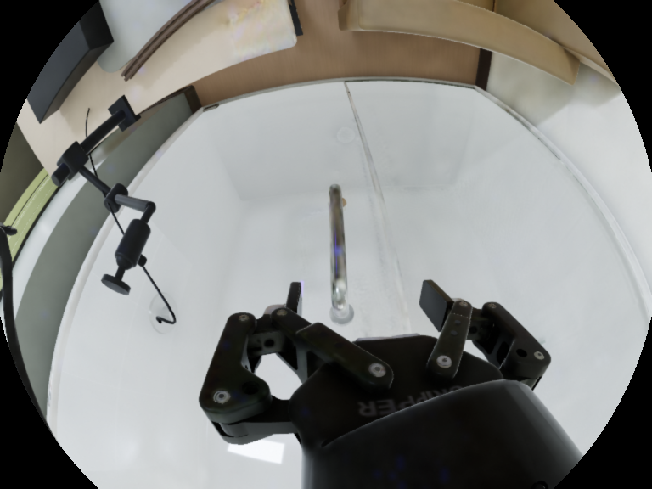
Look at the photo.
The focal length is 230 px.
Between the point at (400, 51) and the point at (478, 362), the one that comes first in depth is the point at (478, 362).
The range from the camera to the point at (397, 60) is 85.1 centimeters.
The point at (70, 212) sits 35.5 centimeters from the camera.
